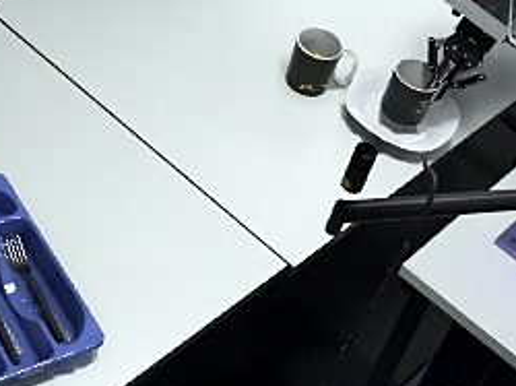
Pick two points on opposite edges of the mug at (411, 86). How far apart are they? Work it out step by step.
Physical size ≈ 12.6 cm
Endpoints: (397, 123), (422, 60)
Size in the image = √((422 - 397)² + (123 - 60)²) = 68 px
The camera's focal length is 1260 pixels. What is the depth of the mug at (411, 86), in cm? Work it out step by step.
Distance from the camera = focal length × physical size / size in the image = 1260 × 12.6 / 68 = 233.5 cm
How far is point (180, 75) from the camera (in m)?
2.24
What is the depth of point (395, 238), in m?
3.17
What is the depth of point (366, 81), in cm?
233.9
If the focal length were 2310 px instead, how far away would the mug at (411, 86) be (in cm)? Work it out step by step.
Distance from the camera = focal length × physical size / size in the image = 2310 × 12.6 / 68 = 428.0 cm
